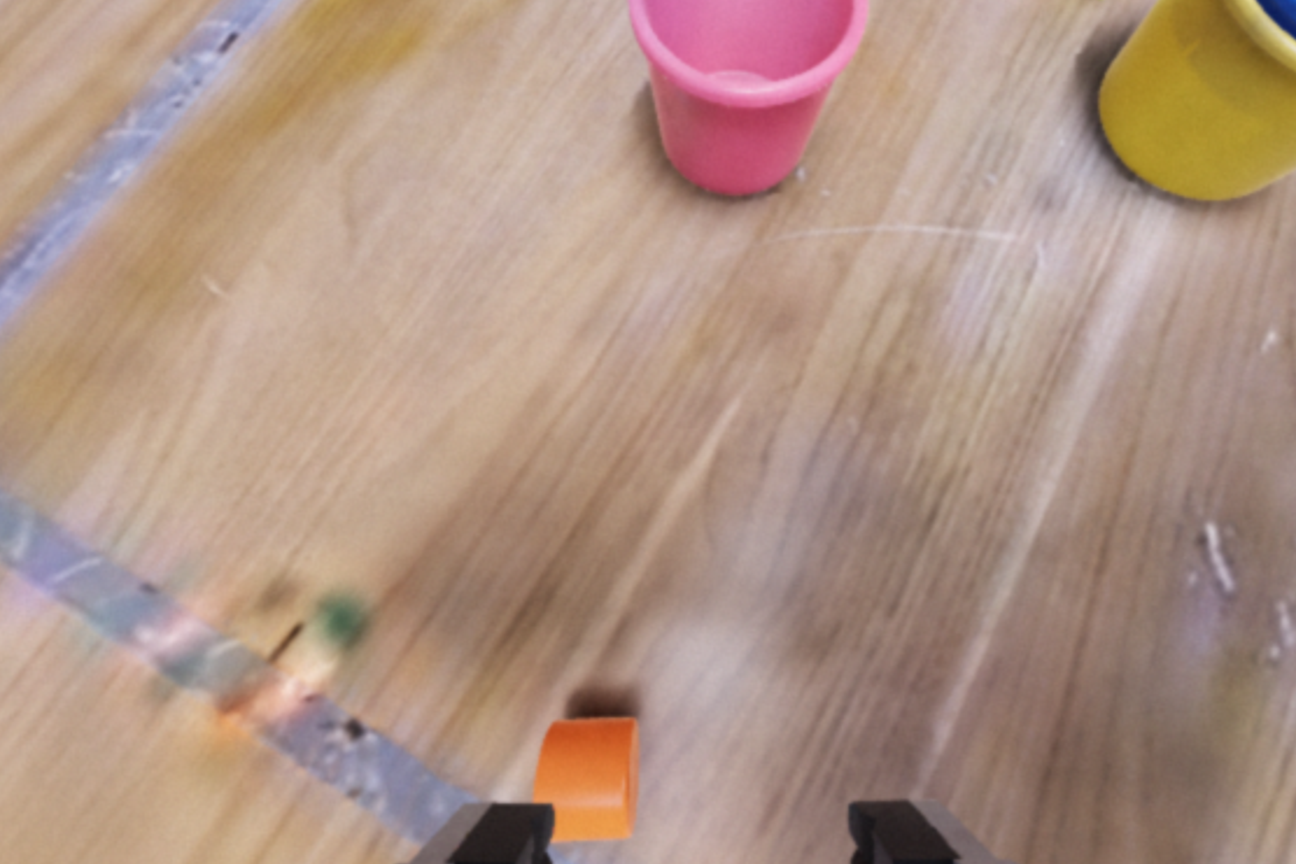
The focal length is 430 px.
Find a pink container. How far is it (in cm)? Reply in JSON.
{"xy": [751, 33], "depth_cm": 15.4}
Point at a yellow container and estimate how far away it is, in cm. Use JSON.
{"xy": [1194, 80], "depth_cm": 13.6}
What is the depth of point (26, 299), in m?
0.15
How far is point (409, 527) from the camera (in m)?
0.14
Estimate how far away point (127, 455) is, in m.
0.14
